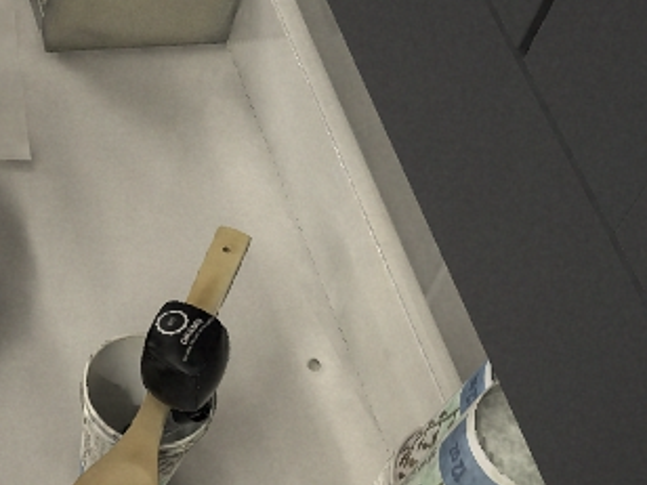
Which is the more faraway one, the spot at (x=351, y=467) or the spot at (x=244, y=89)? spot at (x=244, y=89)
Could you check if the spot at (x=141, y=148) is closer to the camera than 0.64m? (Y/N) N
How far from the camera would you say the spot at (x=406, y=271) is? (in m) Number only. 1.19
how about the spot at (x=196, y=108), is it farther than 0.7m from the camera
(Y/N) Y
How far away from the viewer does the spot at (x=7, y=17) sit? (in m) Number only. 1.38
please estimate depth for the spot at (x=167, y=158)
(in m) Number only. 1.34
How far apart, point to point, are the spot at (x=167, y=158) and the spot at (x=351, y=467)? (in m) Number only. 0.31
